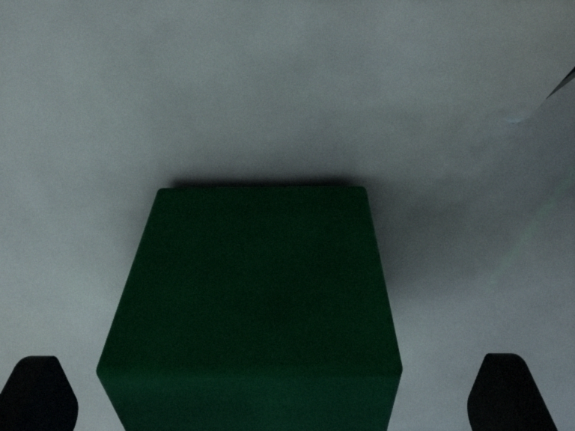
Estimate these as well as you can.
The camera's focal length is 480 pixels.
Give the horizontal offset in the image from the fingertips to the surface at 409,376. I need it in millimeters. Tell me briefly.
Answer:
46 millimeters right or so.
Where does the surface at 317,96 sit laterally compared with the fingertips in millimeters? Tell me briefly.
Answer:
10 millimeters right.
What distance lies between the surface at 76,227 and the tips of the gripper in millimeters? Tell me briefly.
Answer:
About 59 millimeters from the surface at 76,227.
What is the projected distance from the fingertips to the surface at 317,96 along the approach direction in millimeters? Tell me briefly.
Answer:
It's 25 millimeters.
